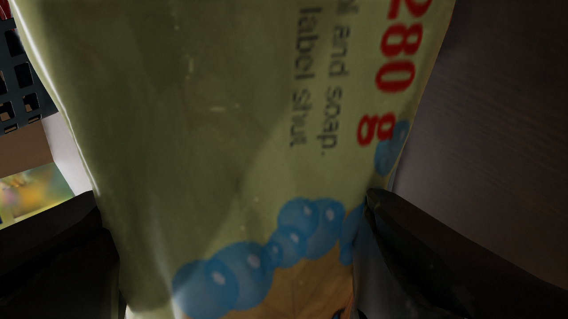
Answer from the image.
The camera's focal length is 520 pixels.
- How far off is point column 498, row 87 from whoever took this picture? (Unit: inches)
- ~5.2 inches
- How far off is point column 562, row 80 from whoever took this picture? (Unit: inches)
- ~4.7 inches
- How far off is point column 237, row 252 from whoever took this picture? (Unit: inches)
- ~2.5 inches
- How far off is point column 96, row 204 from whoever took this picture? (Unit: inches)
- ~2.4 inches
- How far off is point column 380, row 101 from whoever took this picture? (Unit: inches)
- ~2.5 inches
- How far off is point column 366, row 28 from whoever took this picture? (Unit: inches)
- ~2.2 inches
